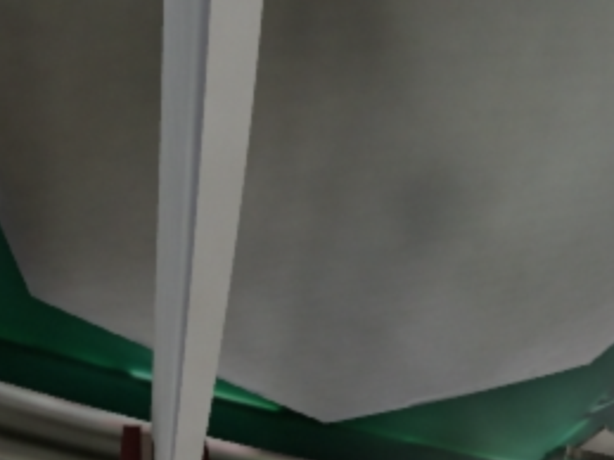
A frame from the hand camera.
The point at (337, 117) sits 166 mm from the camera.
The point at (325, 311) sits 212 mm from the camera.
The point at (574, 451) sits 337 mm from the camera.
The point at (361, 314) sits 217 mm from the camera.
